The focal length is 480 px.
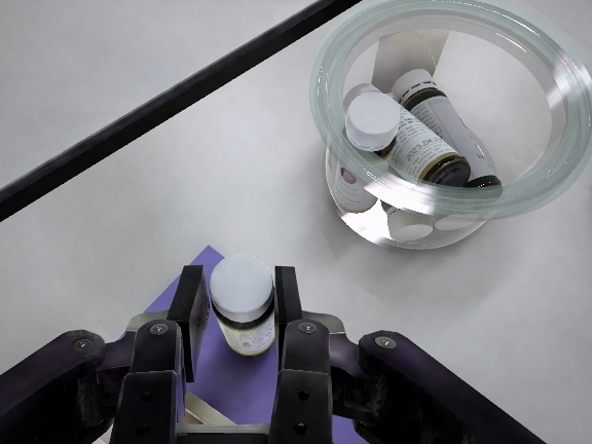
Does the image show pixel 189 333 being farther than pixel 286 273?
No

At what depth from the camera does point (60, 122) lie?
0.282 m

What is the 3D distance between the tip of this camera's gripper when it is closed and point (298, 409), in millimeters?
81

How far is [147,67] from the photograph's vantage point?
304 mm

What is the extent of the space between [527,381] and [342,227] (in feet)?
0.376

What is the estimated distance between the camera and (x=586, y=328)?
9.78 inches

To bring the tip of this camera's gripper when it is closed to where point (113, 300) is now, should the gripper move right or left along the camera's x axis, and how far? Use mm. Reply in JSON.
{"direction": "left", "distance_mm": 74}

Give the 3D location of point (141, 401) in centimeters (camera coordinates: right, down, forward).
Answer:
(-3.1, 3.6, 9.4)

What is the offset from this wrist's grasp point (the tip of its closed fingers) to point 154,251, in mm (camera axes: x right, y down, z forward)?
(-56, -9, 80)

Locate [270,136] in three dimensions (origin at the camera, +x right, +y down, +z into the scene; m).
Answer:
(-0.015, -0.051, 0.287)

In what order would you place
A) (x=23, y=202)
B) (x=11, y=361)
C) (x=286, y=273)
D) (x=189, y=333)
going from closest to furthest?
(x=189, y=333), (x=286, y=273), (x=11, y=361), (x=23, y=202)

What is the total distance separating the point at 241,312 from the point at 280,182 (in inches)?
5.14

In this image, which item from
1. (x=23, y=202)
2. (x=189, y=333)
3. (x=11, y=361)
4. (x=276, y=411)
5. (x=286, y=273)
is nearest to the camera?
(x=276, y=411)

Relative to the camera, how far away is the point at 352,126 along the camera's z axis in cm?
19.7

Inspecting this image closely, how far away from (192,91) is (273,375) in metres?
0.293

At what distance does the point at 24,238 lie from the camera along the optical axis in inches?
9.85

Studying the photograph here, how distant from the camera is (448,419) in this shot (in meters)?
0.102

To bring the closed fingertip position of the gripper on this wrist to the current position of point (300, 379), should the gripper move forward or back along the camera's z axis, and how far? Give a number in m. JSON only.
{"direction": "back", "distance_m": 0.069}

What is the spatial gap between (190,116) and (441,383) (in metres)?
0.228

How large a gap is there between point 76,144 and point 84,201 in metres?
0.040

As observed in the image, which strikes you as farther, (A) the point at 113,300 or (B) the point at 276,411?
(A) the point at 113,300

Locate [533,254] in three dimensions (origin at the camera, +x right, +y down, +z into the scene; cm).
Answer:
(12.5, 1.7, 26.4)

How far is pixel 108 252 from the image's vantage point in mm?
250

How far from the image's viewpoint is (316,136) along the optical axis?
0.946ft

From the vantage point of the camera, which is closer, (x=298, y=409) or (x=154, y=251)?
(x=298, y=409)

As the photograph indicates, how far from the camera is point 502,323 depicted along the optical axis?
24.7cm

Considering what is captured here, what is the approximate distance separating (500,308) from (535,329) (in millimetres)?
19
